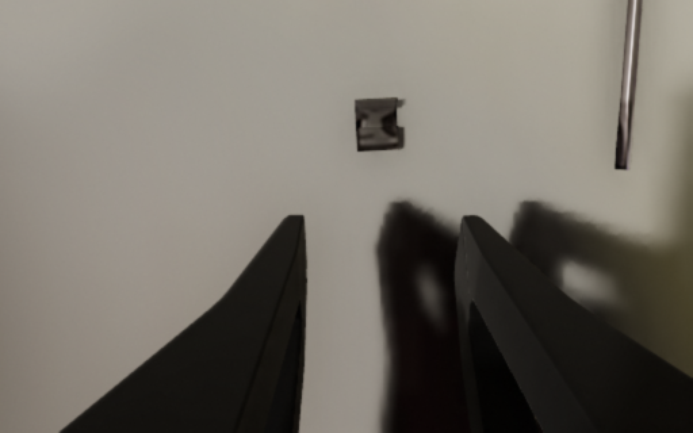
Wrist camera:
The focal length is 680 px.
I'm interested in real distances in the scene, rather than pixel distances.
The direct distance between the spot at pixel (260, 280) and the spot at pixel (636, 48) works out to 10.7cm.
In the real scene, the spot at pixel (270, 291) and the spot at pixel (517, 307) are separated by 3.0cm, point to point.
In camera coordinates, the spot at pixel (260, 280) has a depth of 8.8cm.
